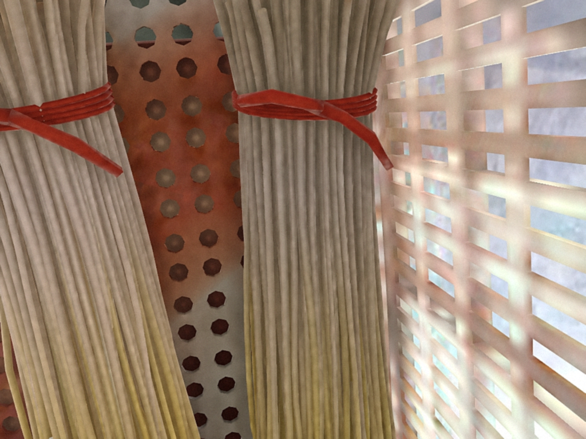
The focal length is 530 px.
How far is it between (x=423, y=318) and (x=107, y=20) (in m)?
0.244

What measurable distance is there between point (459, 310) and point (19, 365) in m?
0.231

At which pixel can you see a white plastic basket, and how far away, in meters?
(460, 28), 0.215 meters

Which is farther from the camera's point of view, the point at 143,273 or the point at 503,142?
the point at 143,273

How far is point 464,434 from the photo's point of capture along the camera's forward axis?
10.33 inches

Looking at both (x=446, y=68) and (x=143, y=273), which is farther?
(x=143, y=273)

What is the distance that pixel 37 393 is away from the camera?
10.77 inches

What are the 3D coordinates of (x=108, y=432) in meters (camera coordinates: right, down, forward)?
(-0.095, 0.110, 0.274)

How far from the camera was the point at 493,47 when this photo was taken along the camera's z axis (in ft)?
0.631

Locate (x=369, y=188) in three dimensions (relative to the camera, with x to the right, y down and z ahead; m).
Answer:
(0.041, -0.016, 0.285)

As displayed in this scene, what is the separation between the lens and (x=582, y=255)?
15.9 cm

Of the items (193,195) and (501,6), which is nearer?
(501,6)

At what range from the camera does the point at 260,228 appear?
28.5 centimetres

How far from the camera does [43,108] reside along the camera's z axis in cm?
23.2

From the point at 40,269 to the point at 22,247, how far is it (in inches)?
0.60

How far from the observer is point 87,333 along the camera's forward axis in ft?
0.865

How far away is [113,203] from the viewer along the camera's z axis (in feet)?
0.878

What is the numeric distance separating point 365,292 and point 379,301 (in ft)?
0.059
